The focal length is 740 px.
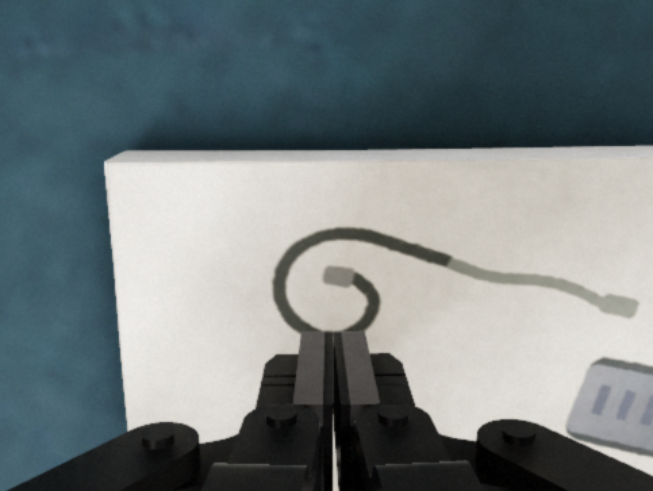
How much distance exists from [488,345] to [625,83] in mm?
76

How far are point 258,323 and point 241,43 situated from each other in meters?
0.07

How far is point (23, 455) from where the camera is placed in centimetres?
21.6

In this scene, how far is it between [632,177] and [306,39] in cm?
8.6

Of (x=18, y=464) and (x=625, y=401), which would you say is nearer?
(x=625, y=401)

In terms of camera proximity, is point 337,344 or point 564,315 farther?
point 564,315

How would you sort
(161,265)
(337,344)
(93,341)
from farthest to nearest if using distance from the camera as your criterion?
(93,341) → (161,265) → (337,344)

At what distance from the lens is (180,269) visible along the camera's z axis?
17.9 cm

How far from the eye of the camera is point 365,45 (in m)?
0.19

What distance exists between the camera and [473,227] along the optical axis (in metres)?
0.18

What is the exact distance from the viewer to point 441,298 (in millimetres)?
182

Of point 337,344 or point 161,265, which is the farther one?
point 161,265

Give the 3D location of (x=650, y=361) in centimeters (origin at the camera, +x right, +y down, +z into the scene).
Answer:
(8.2, 2.9, 18.7)

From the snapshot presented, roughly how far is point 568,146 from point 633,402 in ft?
0.22

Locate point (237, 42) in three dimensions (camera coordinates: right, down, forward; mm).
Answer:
(-23, -51, 189)

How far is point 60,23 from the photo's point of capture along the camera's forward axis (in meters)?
0.19

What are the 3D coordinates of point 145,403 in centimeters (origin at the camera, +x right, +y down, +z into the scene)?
(-4.6, 4.0, 18.7)

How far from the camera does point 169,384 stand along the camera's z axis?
7.33 inches

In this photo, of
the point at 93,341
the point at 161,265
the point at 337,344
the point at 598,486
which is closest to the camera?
the point at 598,486

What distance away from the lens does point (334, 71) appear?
19.1cm

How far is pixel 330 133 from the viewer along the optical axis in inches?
7.68

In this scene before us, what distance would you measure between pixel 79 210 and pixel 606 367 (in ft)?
0.47

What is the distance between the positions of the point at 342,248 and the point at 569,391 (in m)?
0.07
